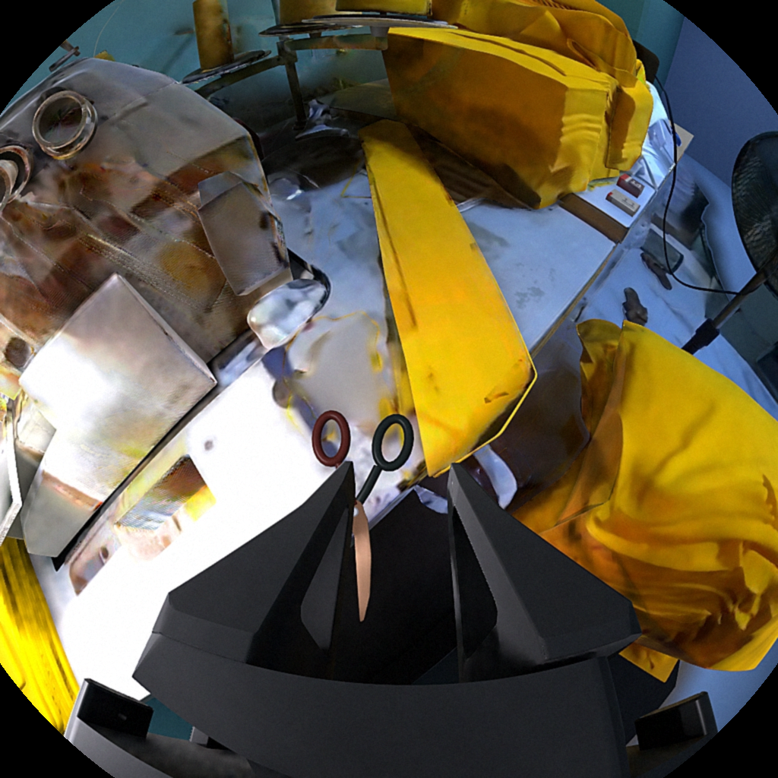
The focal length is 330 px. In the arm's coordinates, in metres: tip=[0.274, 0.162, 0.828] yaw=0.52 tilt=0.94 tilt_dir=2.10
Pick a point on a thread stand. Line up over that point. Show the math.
Thread stand: at (361, 20)
Spot straight below the gripper: (405, 521)
Gap right in the image ≈ -0.022 m
Gap up in the image ≈ 0.244 m
Image right, in the arm's axes = (cos(yaw), sin(yaw)) = (cos(0.52), sin(0.52)) = (0.868, 0.497)
Image up, in the arm's axes = (-sin(yaw), cos(yaw)) = (-0.497, 0.868)
Move = gap right × image right + gap up × image up = -0.022 × (0.868, 0.497) + 0.244 × (-0.497, 0.868) = (-0.140, 0.201) m
Goal = tip + move = (0.274, 0.162) + (-0.140, 0.201) = (0.134, 0.363) m
Distance to move = √((-0.140)² + 0.201²) = 0.245 m
Lined up before the move (within 0.02 m)? 0.245 ≥ 0.02, so no
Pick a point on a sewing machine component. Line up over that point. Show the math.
Sewing machine component: at (150, 383)
Spot straight below the gripper: (405, 521)
Gap right in the image ≈ -0.132 m
Gap up in the image ≈ 0.040 m
Image right, in the arm's axes = (cos(yaw), sin(yaw)) = (cos(0.52), sin(0.52)) = (0.868, 0.497)
Image up, in the arm's axes = (-sin(yaw), cos(yaw)) = (-0.497, 0.868)
Move = gap right × image right + gap up × image up = -0.132 × (0.868, 0.497) + 0.040 × (-0.497, 0.868) = (-0.134, -0.031) m
Goal = tip + move = (0.274, 0.162) + (-0.134, -0.031) = (0.140, 0.131) m
Distance to move = √((-0.134)² + (-0.031)²) = 0.138 m
Lined up before the move (within 0.02 m)? 0.138 ≥ 0.02, so no
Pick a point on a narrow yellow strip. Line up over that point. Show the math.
Narrow yellow strip: at (471, 343)
Spot straight below the gripper: (405, 521)
Gap right in the image ≈ 0.039 m
Gap up in the image ≈ 0.082 m
Image right, in the arm's axes = (cos(yaw), sin(yaw)) = (cos(0.52), sin(0.52)) = (0.868, 0.497)
Image up, in the arm's axes = (-sin(yaw), cos(yaw)) = (-0.497, 0.868)
Move = gap right × image right + gap up × image up = 0.039 × (0.868, 0.497) + 0.082 × (-0.497, 0.868) = (-0.007, 0.091) m
Goal = tip + move = (0.274, 0.162) + (-0.007, 0.091) = (0.267, 0.253) m
Distance to move = √((-0.007)² + 0.091²) = 0.091 m
Lined up before the move (within 0.02 m)? 0.091 ≥ 0.02, so no
